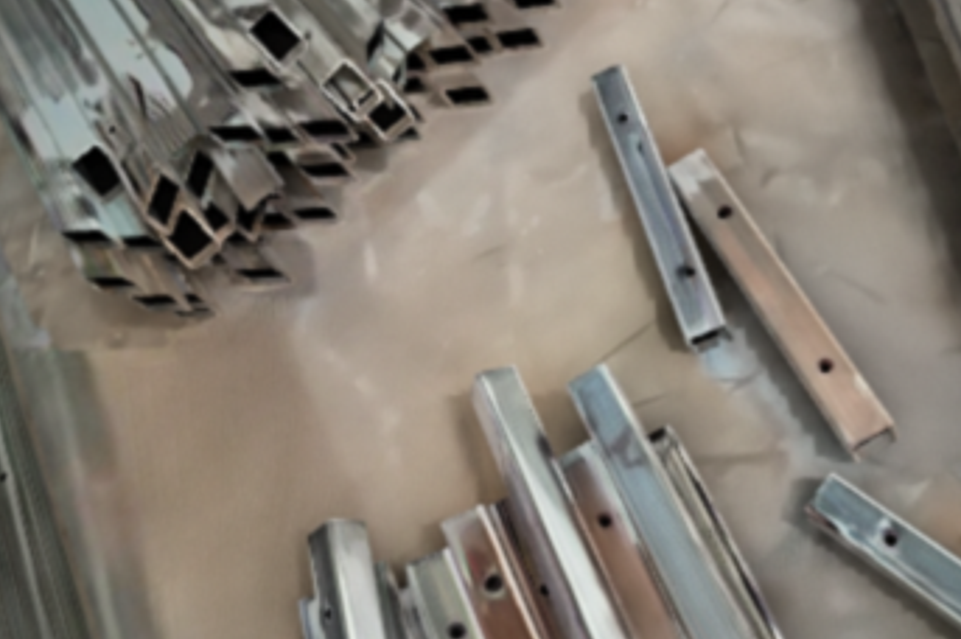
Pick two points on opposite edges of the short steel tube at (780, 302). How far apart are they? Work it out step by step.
True span ≈ 12.8 cm
Edge pixels: (684, 157), (879, 450)
Apparent span = √((879 - 684)² + (450 - 157)²) = 352 px
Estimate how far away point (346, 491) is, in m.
0.40
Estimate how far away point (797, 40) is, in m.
0.42
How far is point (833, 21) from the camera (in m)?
0.42
